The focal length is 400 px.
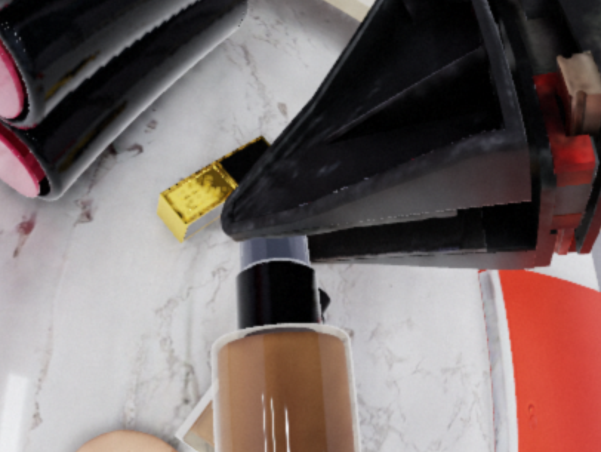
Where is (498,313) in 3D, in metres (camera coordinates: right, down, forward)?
(0.148, 0.061, 0.269)

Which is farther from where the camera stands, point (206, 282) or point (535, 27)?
point (206, 282)

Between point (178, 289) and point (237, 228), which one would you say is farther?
point (178, 289)

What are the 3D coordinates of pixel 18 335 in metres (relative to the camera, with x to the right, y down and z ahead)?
(-0.136, 0.051, 0.154)

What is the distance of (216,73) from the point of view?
0.909 feet

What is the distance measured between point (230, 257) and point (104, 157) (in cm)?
9.6

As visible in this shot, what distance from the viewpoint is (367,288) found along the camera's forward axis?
24.6 cm

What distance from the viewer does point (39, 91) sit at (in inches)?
4.35

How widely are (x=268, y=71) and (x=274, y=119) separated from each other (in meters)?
0.050

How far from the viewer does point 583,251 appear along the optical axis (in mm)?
89

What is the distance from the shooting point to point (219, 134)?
0.253 metres

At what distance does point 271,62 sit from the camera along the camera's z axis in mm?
305

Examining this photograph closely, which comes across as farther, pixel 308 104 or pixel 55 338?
pixel 55 338

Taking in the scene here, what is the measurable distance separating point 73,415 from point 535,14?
8.76 inches

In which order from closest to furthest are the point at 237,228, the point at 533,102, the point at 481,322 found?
1. the point at 533,102
2. the point at 237,228
3. the point at 481,322

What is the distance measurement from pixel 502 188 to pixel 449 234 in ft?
0.121

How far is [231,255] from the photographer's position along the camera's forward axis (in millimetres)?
219

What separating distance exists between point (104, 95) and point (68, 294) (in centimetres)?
10.0

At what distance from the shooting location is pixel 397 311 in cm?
24.8

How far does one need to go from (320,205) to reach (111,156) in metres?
0.176

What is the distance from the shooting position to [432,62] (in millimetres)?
92

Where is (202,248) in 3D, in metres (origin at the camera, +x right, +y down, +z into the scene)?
(-0.054, 0.012, 0.214)

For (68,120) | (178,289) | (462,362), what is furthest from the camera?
(462,362)
